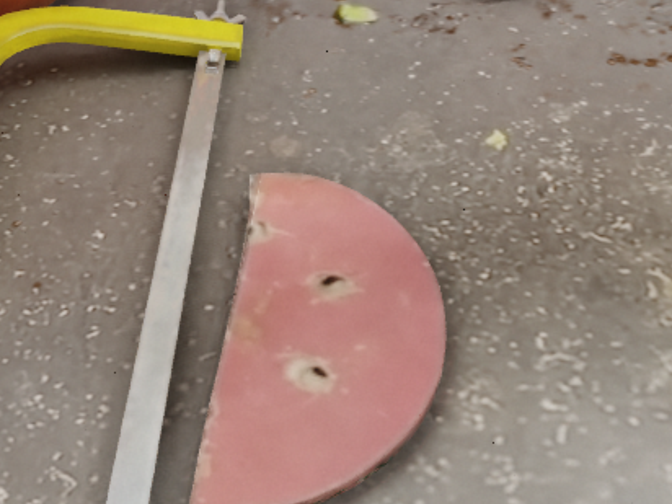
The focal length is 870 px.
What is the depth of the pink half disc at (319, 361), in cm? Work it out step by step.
True size ≈ 7.1 cm
Opposite edges: (223, 343), (438, 384)
Size in the image = √((438 − 223)² + (384 − 343)²) = 219 px
Depth = focal length × true size ÷ size in the image = 870 × 7.1 ÷ 219 = 28.2 cm
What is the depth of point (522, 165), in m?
0.34
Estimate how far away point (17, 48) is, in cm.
39.5
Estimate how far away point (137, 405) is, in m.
0.28
